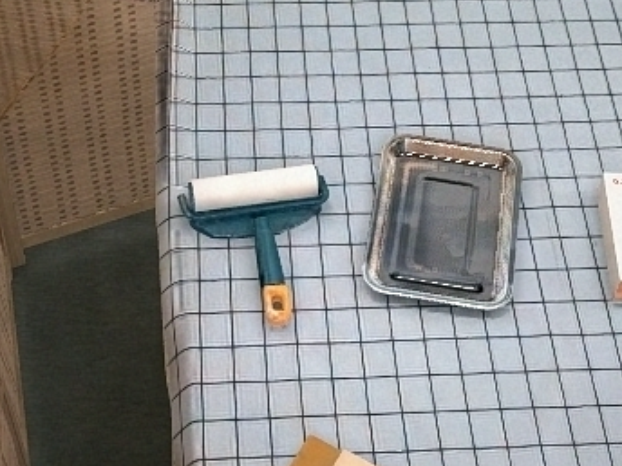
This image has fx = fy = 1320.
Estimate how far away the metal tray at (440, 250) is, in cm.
163.0
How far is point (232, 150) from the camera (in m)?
1.746
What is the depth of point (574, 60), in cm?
186.1
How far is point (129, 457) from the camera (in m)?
2.274
